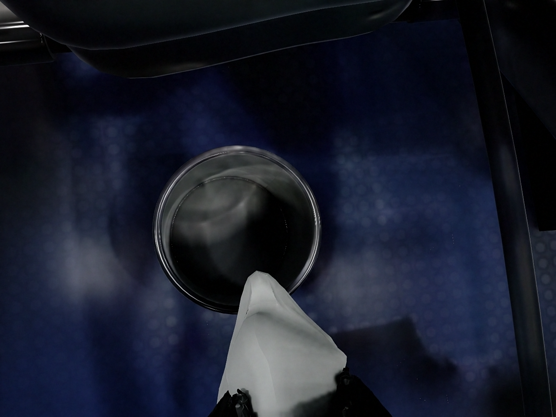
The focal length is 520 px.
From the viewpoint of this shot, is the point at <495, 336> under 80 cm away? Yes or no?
No

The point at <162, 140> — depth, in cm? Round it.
Around 98 cm

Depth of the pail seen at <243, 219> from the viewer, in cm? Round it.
Around 99 cm

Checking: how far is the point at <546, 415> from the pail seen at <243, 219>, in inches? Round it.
Around 24 in

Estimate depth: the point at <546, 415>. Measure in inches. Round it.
Around 21 in

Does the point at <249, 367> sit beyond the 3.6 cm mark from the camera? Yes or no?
Yes

